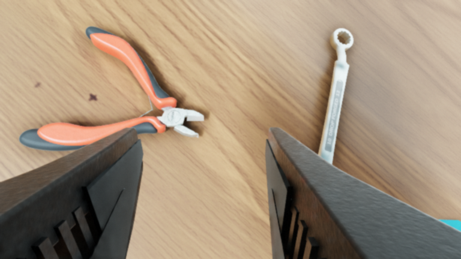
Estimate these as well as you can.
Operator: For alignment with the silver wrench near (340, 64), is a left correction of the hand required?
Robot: No
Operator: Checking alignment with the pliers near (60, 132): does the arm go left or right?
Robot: The answer is left.
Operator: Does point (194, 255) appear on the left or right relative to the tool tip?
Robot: It's left for point (194, 255).
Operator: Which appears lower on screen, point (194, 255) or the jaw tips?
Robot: Point (194, 255) is lower in the image.
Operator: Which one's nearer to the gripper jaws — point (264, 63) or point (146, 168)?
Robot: It would be point (146, 168).
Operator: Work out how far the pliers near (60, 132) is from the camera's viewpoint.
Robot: 20.6 centimetres or so.
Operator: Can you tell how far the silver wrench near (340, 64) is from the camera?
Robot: Maybe 25.9 centimetres.
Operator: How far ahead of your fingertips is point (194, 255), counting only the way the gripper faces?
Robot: 5.9 centimetres ahead.
